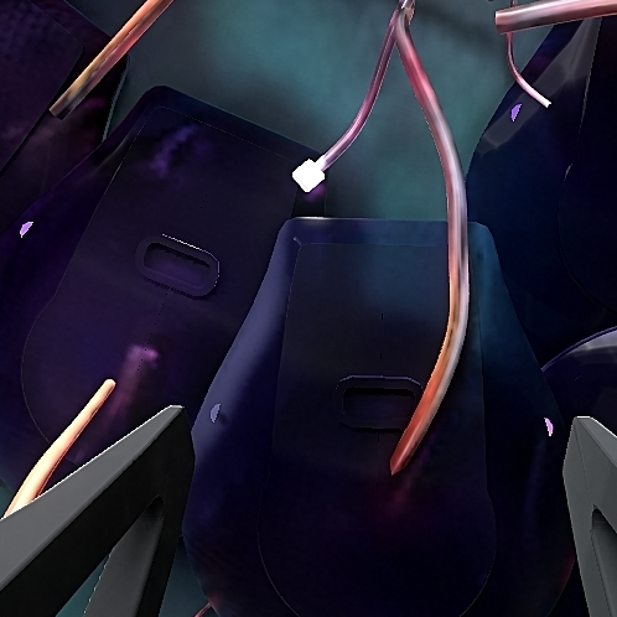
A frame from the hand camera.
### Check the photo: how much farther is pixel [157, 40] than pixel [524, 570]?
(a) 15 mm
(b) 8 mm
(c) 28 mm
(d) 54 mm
c

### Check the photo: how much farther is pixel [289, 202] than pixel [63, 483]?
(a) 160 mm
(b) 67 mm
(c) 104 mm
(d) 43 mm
b

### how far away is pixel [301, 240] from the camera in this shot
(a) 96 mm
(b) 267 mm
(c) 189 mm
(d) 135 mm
d

